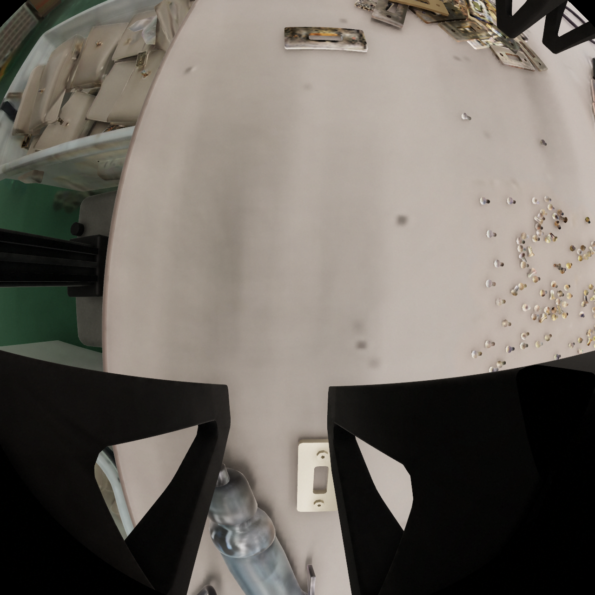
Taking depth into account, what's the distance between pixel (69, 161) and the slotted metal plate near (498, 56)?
80.5 cm
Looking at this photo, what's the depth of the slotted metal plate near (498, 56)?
10.5 cm
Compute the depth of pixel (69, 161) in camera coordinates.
45.7 cm
